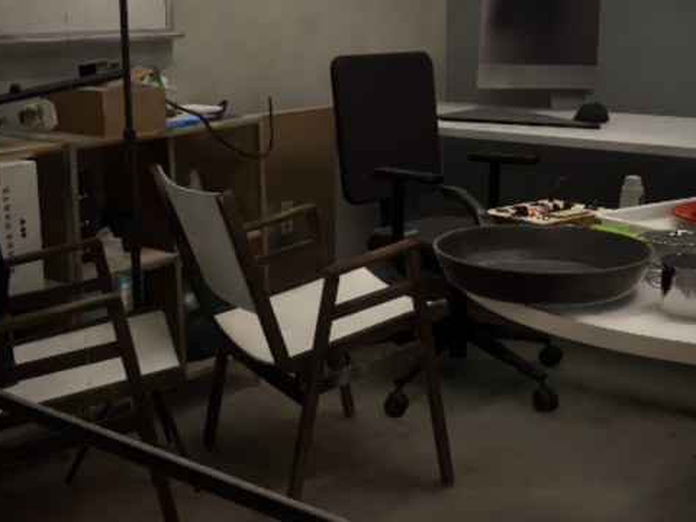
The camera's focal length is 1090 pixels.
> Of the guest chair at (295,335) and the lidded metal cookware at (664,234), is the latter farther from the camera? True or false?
False
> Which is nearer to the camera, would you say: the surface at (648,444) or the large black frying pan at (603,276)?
large black frying pan at (603,276)
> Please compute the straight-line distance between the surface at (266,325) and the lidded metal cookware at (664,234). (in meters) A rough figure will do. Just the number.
0.9
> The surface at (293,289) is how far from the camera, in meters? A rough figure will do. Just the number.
2.8
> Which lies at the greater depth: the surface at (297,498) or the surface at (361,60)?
surface at (361,60)
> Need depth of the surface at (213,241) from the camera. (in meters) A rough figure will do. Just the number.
2.4
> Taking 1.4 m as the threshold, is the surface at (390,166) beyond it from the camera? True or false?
True
